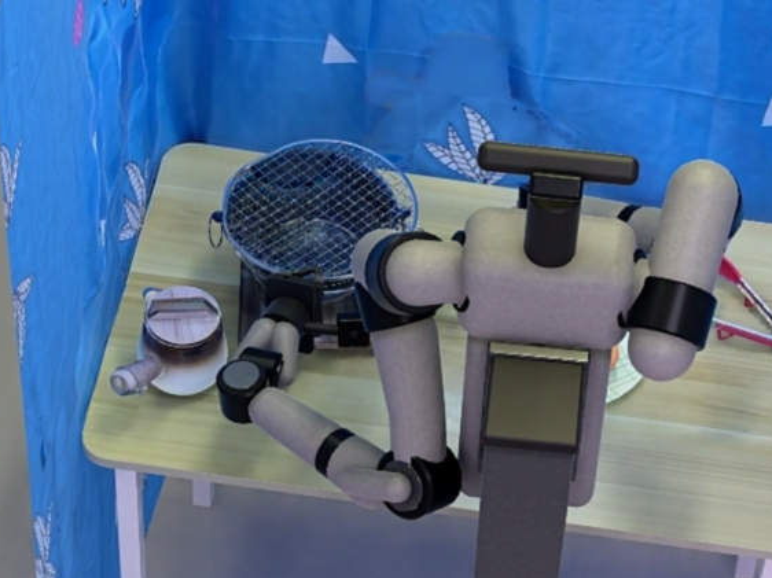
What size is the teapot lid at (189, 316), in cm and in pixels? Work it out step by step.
Real size ≈ 9.6 cm
Edge pixels: (145, 316), (219, 316)
Apparent size = 219 − 145 = 74 px
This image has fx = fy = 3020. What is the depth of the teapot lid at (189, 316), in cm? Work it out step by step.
Depth = focal length × real size ÷ apparent size = 3020 × 9.6 ÷ 74 = 391.8 cm
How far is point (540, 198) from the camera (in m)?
3.359
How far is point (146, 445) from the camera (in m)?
3.983
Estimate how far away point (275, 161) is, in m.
4.128
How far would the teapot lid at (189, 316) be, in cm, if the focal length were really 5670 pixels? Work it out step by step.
Depth = focal length × real size ÷ apparent size = 5670 × 9.6 ÷ 74 = 735.6 cm
